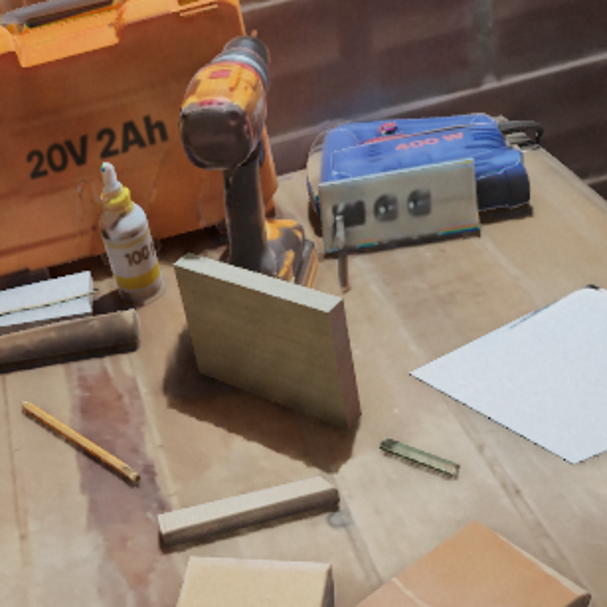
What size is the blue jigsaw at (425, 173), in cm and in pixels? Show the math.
Actual size ≈ 20.0 cm
Opposite edges: (308, 191), (523, 158)
Size in the image = √((523 - 308)² + (191 - 158)²) = 218 px
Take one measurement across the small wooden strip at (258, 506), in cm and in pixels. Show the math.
Actual size ≈ 12.4 cm
Opposite edges: (162, 531), (333, 488)
Size in the image = √((333 - 162)² + (531 - 488)²) = 176 px
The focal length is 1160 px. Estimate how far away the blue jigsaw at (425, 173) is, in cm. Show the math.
Depth = focal length × actual size / size in the image = 1160 × 20.0 / 218 = 106.4 cm
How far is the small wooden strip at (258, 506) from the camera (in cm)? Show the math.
Depth = focal length × actual size / size in the image = 1160 × 12.4 / 176 = 81.7 cm
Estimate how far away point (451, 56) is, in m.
1.214
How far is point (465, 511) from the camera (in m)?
0.788
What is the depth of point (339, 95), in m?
1.214
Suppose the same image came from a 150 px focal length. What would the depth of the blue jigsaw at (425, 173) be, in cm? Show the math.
Depth = focal length × actual size / size in the image = 150 × 20.0 / 218 = 13.8 cm
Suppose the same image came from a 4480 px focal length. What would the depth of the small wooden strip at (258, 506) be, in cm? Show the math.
Depth = focal length × actual size / size in the image = 4480 × 12.4 / 176 = 315.6 cm
